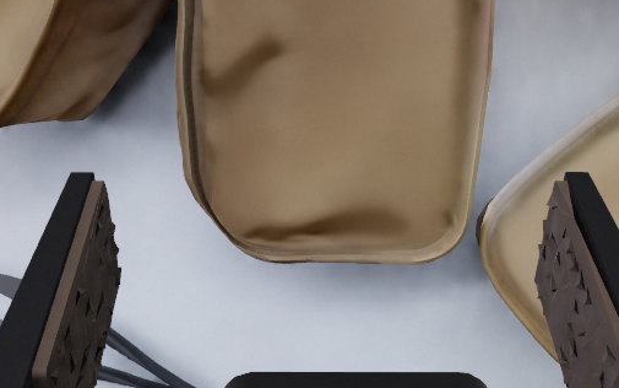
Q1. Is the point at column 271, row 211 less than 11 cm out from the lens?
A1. no

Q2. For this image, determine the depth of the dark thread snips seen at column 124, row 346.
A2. 32.9 cm

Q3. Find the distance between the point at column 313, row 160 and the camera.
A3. 25.6 cm

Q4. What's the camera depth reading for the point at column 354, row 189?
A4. 26.1 cm

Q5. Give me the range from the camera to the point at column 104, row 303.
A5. 16.1 cm

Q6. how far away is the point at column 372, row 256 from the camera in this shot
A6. 27.3 cm

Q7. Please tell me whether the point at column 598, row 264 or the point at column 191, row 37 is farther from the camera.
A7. the point at column 191, row 37

